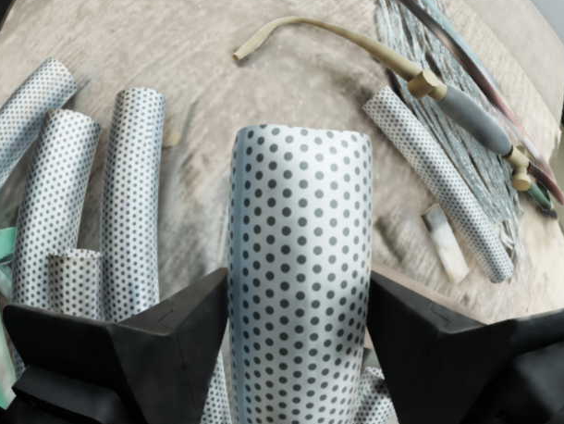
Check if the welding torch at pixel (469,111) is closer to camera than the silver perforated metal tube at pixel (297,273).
No.
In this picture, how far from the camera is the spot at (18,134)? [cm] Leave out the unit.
15.8
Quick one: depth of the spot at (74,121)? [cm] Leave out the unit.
16.6
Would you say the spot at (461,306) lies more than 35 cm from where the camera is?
No.
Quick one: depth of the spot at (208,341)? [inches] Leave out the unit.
3.1
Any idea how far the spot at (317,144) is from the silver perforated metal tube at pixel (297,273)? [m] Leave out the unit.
0.036
